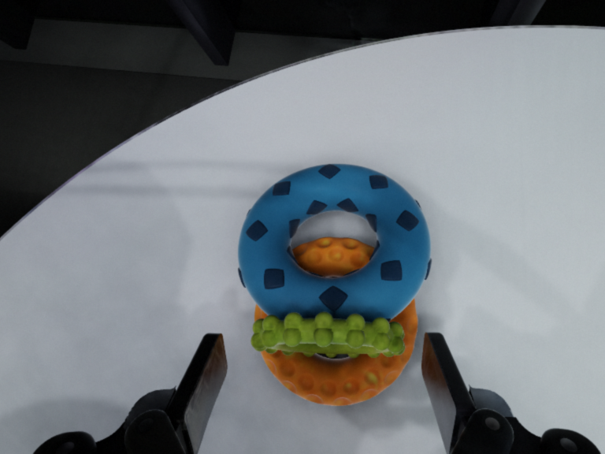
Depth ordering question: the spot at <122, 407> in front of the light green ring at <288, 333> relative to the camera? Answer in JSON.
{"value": false}

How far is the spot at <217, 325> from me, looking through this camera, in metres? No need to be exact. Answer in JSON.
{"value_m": 0.21}

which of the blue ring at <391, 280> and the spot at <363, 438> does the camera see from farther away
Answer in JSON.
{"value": "spot at <363, 438>"}

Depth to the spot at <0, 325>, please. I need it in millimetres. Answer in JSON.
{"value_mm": 236}

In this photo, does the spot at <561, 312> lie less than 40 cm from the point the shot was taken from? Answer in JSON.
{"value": true}

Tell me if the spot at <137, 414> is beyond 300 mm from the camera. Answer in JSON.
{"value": false}

